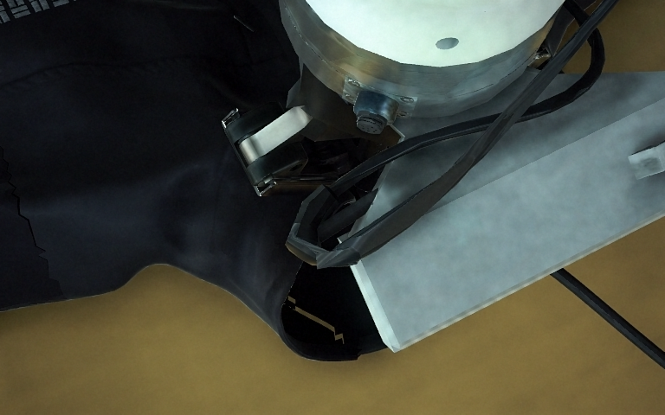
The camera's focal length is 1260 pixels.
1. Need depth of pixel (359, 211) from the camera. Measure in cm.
38.5 centimetres
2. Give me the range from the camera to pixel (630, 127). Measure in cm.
39.4 centimetres
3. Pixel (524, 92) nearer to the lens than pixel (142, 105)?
Yes
